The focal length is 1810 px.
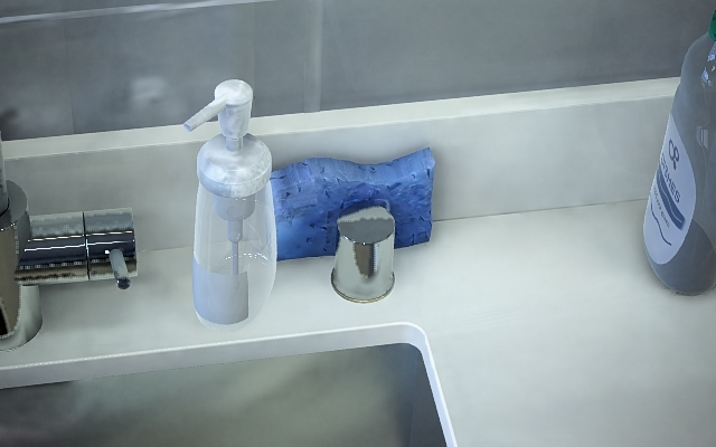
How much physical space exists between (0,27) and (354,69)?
0.235 m

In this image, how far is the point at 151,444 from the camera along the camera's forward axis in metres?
1.280

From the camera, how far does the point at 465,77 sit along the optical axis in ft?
4.049

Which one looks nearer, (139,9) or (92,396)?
(139,9)

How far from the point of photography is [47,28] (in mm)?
1140

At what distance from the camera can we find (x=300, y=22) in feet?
3.852

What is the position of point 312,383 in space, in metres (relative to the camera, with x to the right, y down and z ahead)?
(-0.032, 0.112, 1.265)

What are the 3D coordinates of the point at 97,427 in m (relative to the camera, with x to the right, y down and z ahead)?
(-0.180, 0.141, 1.256)

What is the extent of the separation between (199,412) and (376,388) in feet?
0.412

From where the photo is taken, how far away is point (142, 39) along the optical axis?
45.67 inches

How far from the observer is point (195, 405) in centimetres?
125.8

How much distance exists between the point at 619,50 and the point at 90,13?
1.190 feet

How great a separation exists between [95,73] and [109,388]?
0.710 feet

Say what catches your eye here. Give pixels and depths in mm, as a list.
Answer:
- faucet handle (112, 244): 1164 mm
- soap dispenser (229, 303): 1197 mm
- metal sink fitting cap (371, 256): 1219 mm

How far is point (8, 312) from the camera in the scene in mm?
1180

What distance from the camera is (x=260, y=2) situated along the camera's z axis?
1156 millimetres
